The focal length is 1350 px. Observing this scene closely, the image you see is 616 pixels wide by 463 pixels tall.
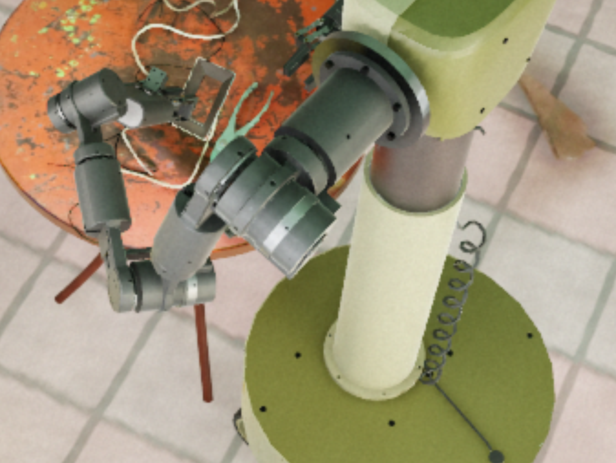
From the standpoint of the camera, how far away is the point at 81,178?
1818 mm

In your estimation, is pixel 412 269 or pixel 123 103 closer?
pixel 123 103

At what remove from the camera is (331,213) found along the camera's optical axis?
5.043 feet

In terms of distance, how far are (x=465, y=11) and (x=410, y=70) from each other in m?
0.095

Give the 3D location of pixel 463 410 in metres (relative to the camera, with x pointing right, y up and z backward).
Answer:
(0.287, -0.332, -2.504)

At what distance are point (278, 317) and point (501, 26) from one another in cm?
110.9

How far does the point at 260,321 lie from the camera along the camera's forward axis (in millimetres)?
2576

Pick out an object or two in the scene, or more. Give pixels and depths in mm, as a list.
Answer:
- slip joint pliers [216,150]: 2310 mm

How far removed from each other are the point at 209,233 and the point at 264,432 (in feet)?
2.999

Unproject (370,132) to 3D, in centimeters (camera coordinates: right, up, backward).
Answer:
(7.3, 11.5, -158.5)

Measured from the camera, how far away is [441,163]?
1.907 metres

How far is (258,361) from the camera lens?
2530 mm

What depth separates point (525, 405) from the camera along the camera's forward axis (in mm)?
2518

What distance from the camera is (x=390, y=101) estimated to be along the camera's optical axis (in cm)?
159.8

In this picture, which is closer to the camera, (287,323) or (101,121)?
(101,121)

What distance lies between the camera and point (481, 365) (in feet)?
8.387

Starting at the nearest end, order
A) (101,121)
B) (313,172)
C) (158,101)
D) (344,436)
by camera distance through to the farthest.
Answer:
(313,172) → (101,121) → (158,101) → (344,436)

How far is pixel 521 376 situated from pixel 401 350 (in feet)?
0.976
